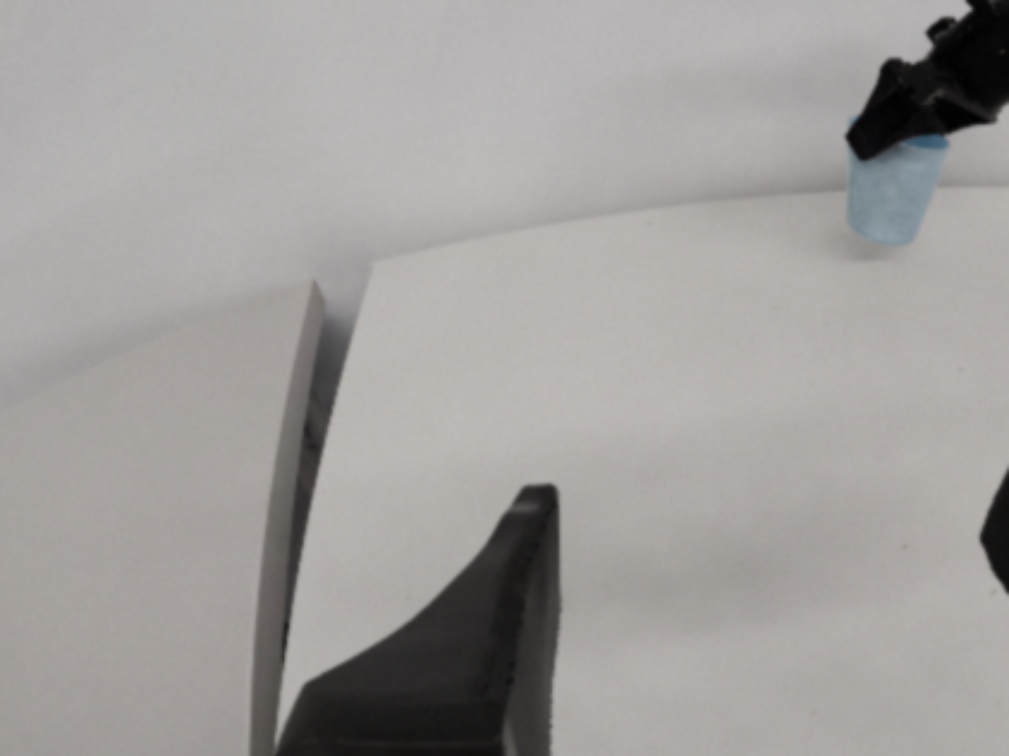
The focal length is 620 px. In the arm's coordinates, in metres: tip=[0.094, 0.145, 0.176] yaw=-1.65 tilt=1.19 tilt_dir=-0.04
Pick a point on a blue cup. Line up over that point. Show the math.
Blue cup: at (897, 218)
Where the gripper would land: (739, 730)
Gap right in the image: about 0.166 m
Gap up in the image: about 0.294 m
Image right, in the arm's axes = (cos(yaw), sin(yaw)) = (cos(-1.65), sin(-1.65)) = (-0.079, -0.997)
Image up, in the arm's axes = (-sin(yaw), cos(yaw)) = (0.997, -0.079)
Move = gap right * image right + gap up * image up = 0.166 * (-0.079, -0.997) + 0.294 * (0.997, -0.079) = (0.280, -0.189) m
New position = tip + move = (0.094, 0.145) + (0.280, -0.189) = (0.374, -0.044) m
Length of the move = sqrt(0.280^2 + (-0.189)^2) = 0.338 m
Lined up before the move (within 0.02 m)? 0.338 >= 0.02, so no
